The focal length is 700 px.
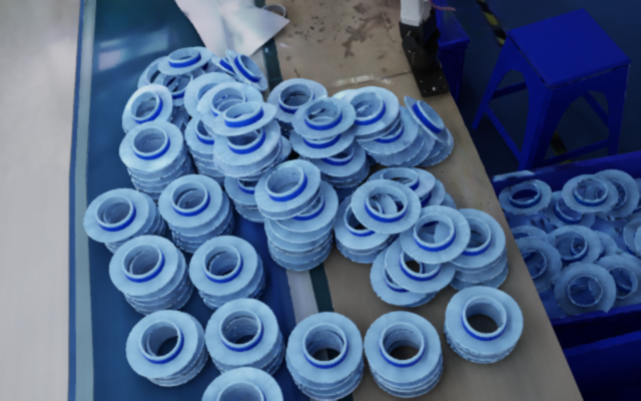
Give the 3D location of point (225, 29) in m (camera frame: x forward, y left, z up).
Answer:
(1.870, 0.253, 0.457)

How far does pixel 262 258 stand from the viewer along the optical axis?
1451mm

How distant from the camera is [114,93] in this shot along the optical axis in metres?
1.777

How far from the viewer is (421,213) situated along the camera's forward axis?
137.9cm

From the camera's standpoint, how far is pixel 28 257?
1499mm

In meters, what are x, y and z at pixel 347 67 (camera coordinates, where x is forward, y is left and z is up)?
(1.757, -0.067, 0.334)

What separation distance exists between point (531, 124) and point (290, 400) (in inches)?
53.81

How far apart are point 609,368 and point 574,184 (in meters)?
0.484

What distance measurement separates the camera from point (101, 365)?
1340mm

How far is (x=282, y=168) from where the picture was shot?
1.372 metres

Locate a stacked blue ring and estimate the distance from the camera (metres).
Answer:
(514, 319), 1.243 metres

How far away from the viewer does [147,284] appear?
1.328 meters

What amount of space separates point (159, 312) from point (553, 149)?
174.5cm

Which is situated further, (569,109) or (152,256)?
(569,109)

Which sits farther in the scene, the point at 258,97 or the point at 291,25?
the point at 291,25

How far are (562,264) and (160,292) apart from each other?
936mm

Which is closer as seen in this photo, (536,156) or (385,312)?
(385,312)

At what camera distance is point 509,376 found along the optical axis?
4.122 feet
